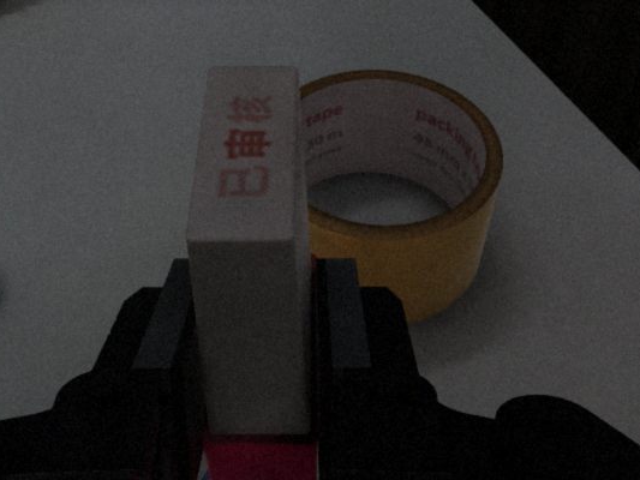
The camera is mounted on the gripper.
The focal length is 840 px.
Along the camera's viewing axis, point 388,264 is 10.9 in out.
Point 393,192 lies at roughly 13.8 in from the camera.
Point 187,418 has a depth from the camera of 4.5 in.
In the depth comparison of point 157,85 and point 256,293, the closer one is point 256,293.
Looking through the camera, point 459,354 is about 11.8 in away.
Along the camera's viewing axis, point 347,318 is 4.8 in out.
